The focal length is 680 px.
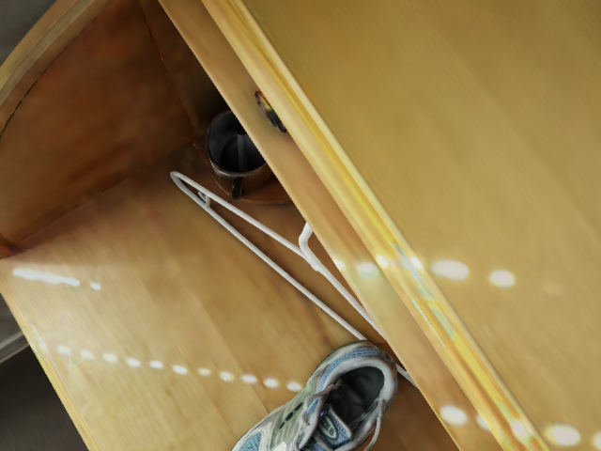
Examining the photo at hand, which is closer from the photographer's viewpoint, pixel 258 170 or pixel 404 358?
pixel 404 358

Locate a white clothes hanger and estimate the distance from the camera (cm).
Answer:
(321, 268), 68.4 cm

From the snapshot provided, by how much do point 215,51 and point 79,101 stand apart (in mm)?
195

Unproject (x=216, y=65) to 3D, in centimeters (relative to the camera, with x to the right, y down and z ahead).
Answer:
(-5.8, -11.1, 47.4)

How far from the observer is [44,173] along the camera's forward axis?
2.284ft

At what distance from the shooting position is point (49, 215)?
79.8 cm

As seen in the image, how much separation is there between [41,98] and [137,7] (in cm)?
11.5

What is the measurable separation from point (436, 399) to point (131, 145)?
0.470 metres

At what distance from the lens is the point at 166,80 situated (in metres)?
0.672

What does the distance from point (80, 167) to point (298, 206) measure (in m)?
0.364

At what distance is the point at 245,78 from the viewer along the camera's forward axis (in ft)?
1.538

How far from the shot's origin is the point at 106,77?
603mm

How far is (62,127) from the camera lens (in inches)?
25.01

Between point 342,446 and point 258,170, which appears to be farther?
point 258,170

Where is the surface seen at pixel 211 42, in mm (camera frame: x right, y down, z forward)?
(-62, -127, 475)

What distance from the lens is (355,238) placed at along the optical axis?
0.447m

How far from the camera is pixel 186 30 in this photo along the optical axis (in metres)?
0.481

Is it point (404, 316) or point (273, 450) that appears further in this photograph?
point (273, 450)
